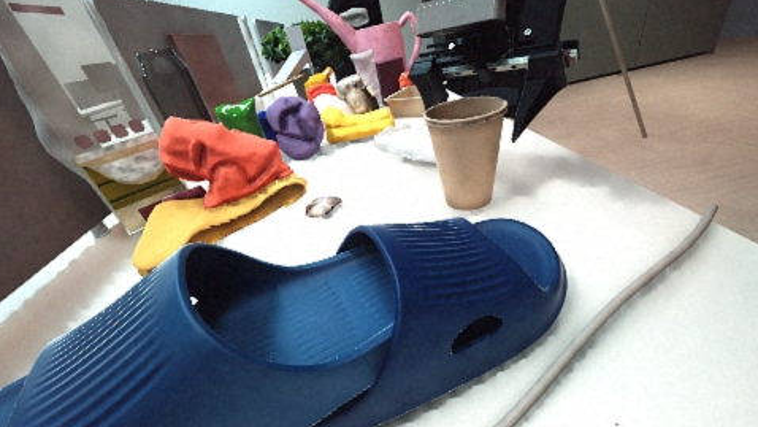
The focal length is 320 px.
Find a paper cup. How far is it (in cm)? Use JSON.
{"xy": [468, 130], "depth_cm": 29.1}
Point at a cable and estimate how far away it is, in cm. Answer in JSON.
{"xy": [517, 408], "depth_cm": 16.8}
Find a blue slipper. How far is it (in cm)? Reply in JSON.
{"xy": [467, 294], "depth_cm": 17.9}
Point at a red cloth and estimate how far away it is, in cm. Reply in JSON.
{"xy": [233, 154], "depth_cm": 42.7}
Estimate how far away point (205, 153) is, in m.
0.417
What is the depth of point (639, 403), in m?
0.166
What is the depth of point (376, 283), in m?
0.207
